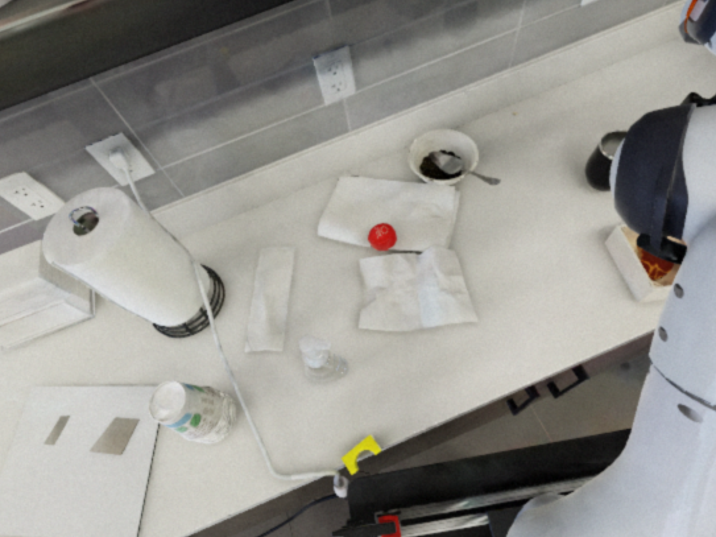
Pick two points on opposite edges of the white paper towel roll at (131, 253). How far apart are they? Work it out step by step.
Actual size ≈ 16.4 cm
Endpoints: (104, 298), (153, 220)
Apparent size = √((153 - 104)² + (298 - 220)²) = 92 px
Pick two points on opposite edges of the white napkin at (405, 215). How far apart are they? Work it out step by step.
Actual size ≈ 28.5 cm
Endpoints: (325, 207), (454, 221)
Apparent size = √((454 - 325)² + (221 - 207)²) = 130 px
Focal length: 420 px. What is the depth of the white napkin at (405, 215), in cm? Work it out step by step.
Depth = focal length × actual size / apparent size = 420 × 28.5 / 130 = 92.1 cm
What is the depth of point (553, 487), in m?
0.64
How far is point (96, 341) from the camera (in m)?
0.90
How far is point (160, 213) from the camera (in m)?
0.92
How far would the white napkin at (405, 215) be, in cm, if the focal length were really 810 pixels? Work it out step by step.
Depth = focal length × actual size / apparent size = 810 × 28.5 / 130 = 177.6 cm
